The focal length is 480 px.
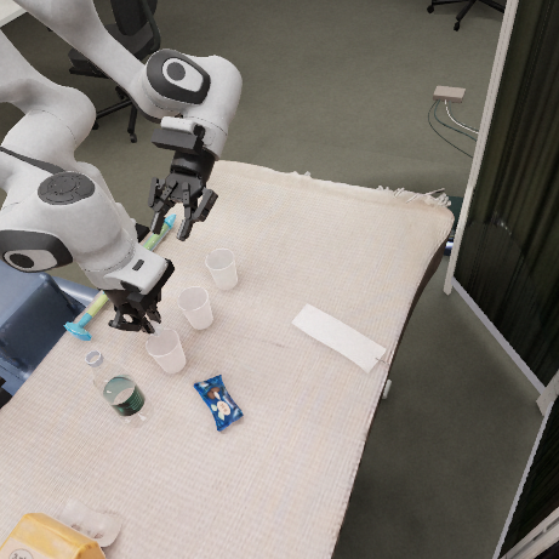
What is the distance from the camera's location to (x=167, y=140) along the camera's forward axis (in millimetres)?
845

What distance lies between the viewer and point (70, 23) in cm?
81.8

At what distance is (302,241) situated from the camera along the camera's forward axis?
1.21 metres

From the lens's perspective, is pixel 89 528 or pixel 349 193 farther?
pixel 349 193

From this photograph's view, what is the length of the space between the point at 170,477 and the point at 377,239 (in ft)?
2.33

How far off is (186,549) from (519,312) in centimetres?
123.1

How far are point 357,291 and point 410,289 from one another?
0.391 ft

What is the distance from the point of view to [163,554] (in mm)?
787

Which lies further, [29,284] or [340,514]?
[29,284]

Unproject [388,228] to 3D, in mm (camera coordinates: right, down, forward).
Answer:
(276, -128, 1205)

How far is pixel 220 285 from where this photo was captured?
1128mm

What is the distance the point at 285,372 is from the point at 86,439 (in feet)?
1.33

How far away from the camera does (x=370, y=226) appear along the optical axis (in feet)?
4.00

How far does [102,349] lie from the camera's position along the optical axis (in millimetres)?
1074

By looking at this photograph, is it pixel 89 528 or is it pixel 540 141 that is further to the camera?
pixel 540 141

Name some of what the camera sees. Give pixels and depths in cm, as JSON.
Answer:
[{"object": "clear plastic bottle", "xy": [125, 389], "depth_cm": 84.2}, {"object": "white paper strip", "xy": [320, 331], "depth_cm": 102.5}, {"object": "blue snack packet", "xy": [218, 393], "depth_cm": 94.7}, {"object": "white paper cup", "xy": [223, 279], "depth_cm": 110.4}]

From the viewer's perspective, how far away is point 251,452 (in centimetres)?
87.8

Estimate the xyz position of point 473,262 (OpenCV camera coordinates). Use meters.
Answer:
(0.688, -0.060, 1.684)
